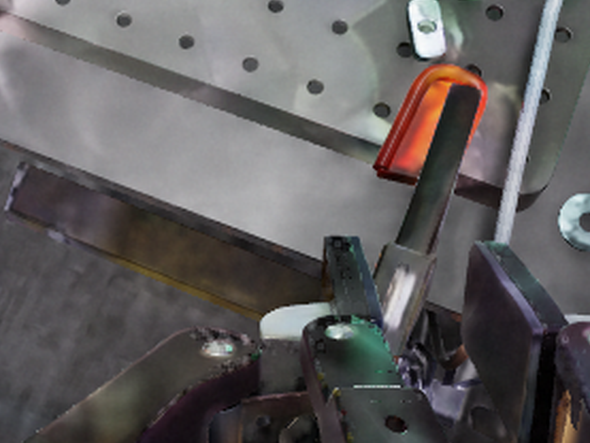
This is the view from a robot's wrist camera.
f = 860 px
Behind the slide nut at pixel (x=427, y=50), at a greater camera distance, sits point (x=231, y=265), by 29 inches.
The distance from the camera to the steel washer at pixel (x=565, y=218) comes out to 13 inches.
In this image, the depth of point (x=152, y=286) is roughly 45 inches.
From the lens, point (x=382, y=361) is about 5 inches away.
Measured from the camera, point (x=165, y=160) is 13 inches away.
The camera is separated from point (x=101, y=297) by 45 inches.
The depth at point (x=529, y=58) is 13 inches.
